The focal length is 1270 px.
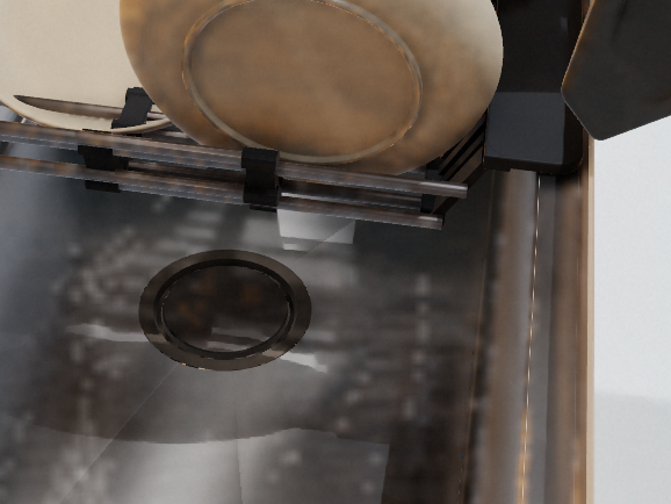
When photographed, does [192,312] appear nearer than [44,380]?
No

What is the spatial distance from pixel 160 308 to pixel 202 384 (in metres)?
0.078

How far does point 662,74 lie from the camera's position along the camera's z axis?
0.664 ft

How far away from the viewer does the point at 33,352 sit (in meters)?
0.786

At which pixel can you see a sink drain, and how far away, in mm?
[217, 312], 819 mm

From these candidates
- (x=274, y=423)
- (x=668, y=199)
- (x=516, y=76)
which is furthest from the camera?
(x=274, y=423)

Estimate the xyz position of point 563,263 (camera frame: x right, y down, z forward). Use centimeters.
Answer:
(10.5, 0.5, 58.3)

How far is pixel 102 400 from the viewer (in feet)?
2.495

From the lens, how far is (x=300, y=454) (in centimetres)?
73.5

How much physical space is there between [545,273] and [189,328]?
0.992 feet

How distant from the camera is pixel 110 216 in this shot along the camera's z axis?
88.4 cm

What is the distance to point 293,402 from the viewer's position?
76.6cm

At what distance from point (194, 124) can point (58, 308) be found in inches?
8.31

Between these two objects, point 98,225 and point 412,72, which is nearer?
point 412,72

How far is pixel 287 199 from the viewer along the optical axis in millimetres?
676

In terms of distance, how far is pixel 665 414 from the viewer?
463 mm

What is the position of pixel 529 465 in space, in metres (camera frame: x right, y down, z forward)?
(0.076, 0.083, 0.494)

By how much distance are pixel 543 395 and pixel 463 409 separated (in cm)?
24.5
